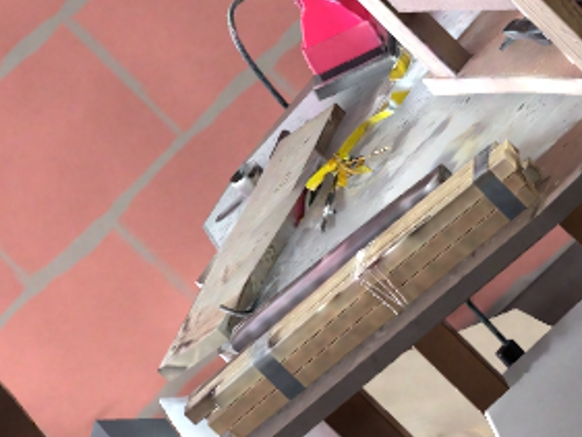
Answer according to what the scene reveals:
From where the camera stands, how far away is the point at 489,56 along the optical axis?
304.1 cm

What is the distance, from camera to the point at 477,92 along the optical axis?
10.004ft

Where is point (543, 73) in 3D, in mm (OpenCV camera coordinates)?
(202, -116, 2911)

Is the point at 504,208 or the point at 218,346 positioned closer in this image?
the point at 504,208

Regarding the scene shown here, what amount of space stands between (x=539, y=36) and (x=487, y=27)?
17.8 cm

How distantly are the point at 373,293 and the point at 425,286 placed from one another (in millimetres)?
40

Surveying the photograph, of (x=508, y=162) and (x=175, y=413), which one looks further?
(x=175, y=413)

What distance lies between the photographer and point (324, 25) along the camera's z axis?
328.8 centimetres

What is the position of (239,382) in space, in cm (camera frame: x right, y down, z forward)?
(-4.0, 12.8, 284.7)

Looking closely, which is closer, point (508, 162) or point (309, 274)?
point (508, 162)

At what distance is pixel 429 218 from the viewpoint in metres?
2.781

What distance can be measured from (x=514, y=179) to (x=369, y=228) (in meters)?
0.210

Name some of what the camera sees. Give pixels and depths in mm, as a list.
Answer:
- wooden board (233, 274): 3149 mm
- yellow curled strip (402, 85): 3202 mm

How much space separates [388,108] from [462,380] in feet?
1.151

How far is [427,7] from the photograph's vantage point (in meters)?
2.985

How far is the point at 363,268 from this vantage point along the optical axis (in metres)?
2.809

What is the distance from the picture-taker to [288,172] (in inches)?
127.65

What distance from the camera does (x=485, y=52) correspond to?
3.057 meters
